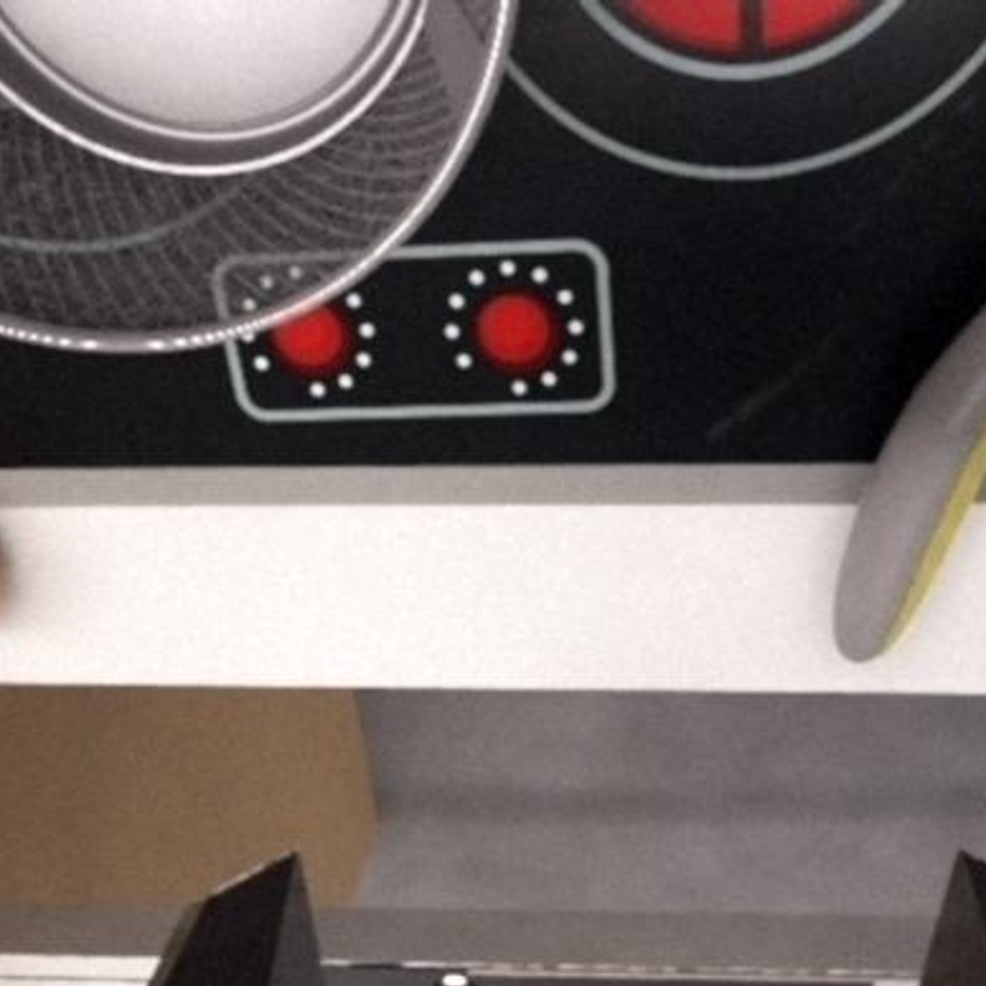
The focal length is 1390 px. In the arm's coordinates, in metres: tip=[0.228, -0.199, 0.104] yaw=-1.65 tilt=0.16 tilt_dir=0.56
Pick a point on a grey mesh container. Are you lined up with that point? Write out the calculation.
Grey mesh container: at (143, 52)
Spot straight below the gripper: (674, 313)
Offset right in the picture ≈ -0.092 m
Offset up in the picture ≈ 0.044 m
Picture right, in the arm's axes = (cos(yaw), sin(yaw)) = (cos(-1.65), sin(-1.65)) = (-0.079, -0.997)
Picture up, in the arm's axes = (-sin(yaw), cos(yaw)) = (0.997, -0.079)
Move = offset right × picture right + offset up × picture up = -0.092 × (-0.079, -0.997) + 0.044 × (0.997, -0.079) = (0.051, 0.088) m
Target = tip + move = (0.228, -0.199) + (0.051, 0.088) = (0.279, -0.111) m
Distance to move = √(0.051² + 0.088²) = 0.102 m
Lined up (within 0.02 m)? 0.102 ≥ 0.02, so no
